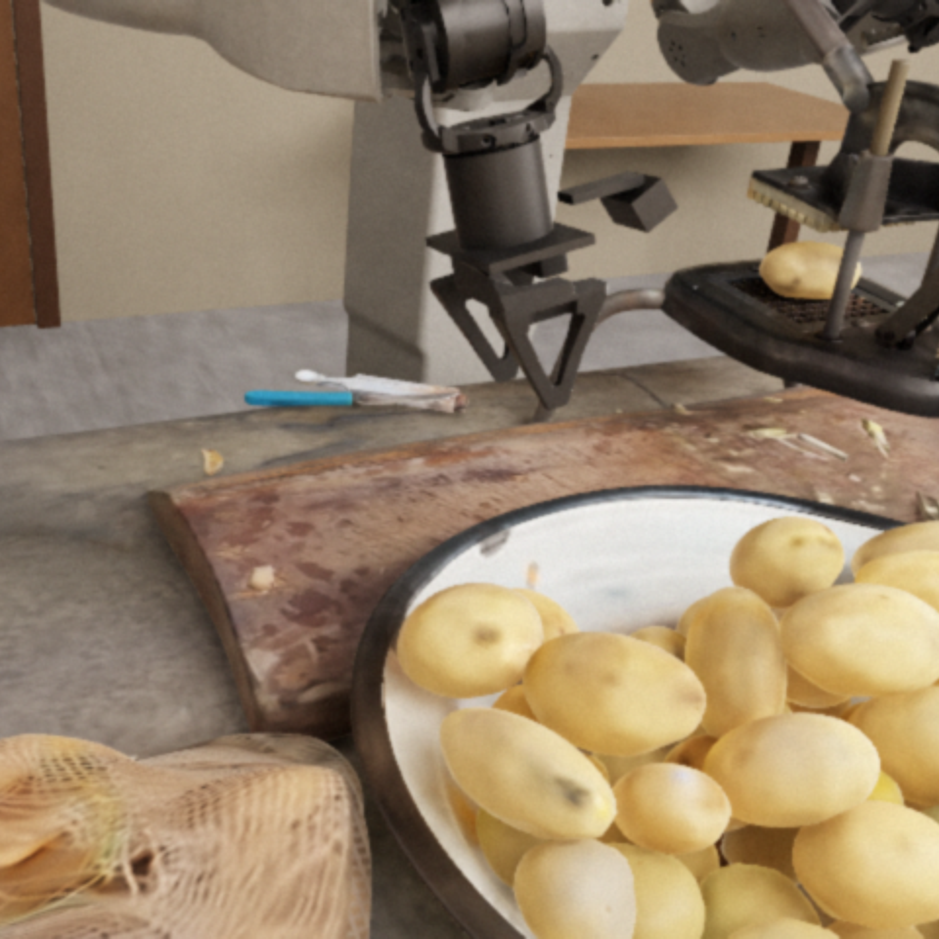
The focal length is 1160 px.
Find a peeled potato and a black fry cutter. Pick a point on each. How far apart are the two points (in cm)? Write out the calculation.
Peeled potato: at (777, 771), depth ≈ 49.9 cm
Black fry cutter: at (885, 353), depth ≈ 84.3 cm
Gap in the image plane ≈ 29.2 cm
Depth gap = 84.3 - 49.9 = 34.4 cm
Straight-line distance = √(gap in the image plane² + depth gap²) = √(29.2² + 34.4²) = 45.1 cm
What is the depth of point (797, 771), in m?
0.494
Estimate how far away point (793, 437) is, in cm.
98.6
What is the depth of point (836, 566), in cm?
62.0
